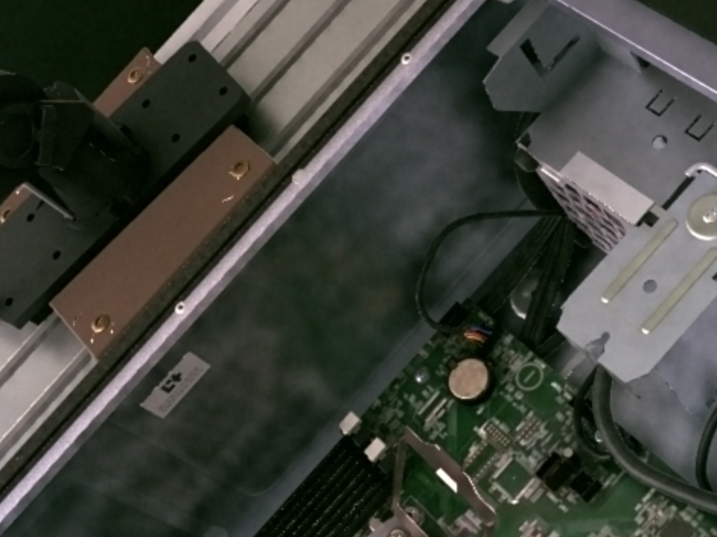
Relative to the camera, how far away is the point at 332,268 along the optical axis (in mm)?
586

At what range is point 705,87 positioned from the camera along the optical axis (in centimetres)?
46.8

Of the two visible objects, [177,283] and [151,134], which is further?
[151,134]

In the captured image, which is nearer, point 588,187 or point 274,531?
point 588,187

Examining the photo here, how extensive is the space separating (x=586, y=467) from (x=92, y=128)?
34.4 centimetres

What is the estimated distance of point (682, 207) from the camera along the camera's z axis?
52.6cm

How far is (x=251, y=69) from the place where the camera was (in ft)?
2.698

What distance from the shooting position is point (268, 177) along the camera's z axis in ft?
1.770

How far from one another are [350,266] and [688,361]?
15.7 centimetres

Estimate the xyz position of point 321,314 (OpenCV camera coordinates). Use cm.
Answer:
(-1.7, 2.1, 59.9)

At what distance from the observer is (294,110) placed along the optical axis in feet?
2.596

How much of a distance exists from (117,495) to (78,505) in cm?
1.9

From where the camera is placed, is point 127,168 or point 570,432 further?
point 127,168

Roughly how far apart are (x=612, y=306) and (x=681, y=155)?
69 mm

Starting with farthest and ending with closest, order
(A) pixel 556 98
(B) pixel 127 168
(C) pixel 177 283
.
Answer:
(B) pixel 127 168 > (A) pixel 556 98 > (C) pixel 177 283

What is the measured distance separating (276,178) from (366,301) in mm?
100

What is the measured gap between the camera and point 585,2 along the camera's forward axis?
0.507m

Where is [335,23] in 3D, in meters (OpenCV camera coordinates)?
(-0.014, -0.150, 0.806)

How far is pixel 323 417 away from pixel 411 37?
20.1 centimetres

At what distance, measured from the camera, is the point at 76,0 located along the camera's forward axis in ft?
7.433

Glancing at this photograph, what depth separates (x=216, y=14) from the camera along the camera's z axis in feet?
2.853

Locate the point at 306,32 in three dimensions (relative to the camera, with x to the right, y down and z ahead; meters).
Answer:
(-0.032, -0.146, 0.815)

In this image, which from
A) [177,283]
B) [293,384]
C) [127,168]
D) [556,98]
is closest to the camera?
[177,283]
